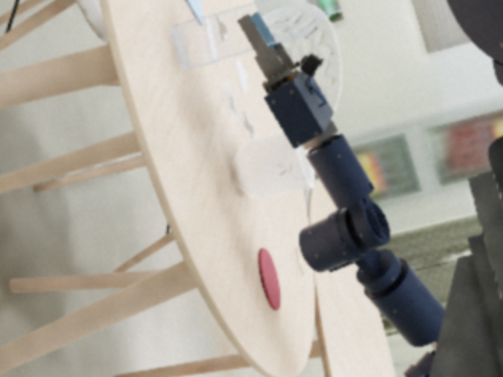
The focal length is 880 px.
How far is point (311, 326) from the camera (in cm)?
152.3
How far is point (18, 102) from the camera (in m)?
1.146
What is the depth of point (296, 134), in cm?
107.5
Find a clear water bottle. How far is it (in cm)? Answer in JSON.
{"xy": [212, 35], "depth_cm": 112.3}
